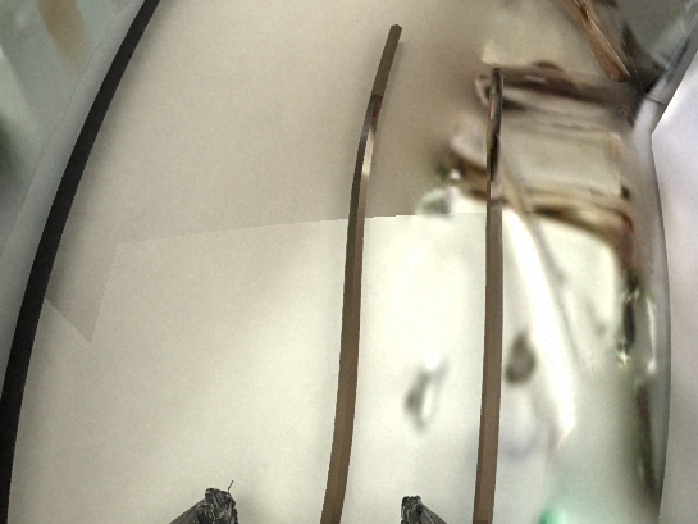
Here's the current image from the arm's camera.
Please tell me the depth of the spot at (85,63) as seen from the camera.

Depth: 5 inches.

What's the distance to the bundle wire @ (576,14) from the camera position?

The bundle wire @ (576,14) sits about 7 inches away.

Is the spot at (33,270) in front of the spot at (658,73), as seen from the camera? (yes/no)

Yes

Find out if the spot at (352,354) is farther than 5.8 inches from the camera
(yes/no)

No

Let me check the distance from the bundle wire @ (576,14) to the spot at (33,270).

Somewhere around 9 inches.

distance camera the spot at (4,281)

Its depth is about 4 inches.

